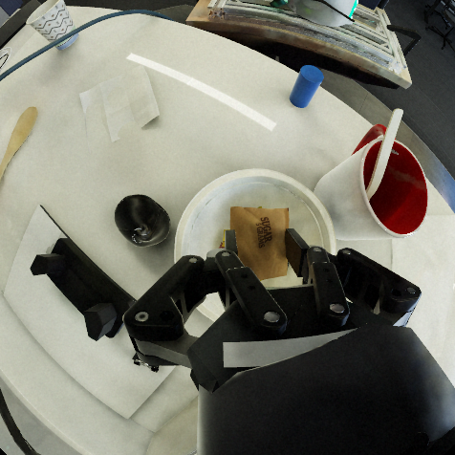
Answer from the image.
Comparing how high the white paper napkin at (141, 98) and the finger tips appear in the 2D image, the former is higher.
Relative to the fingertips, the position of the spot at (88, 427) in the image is lower.
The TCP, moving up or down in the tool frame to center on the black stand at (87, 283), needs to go 8 cm down.
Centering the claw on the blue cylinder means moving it 7 cm right and 15 cm up.
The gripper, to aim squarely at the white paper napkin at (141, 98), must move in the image up.
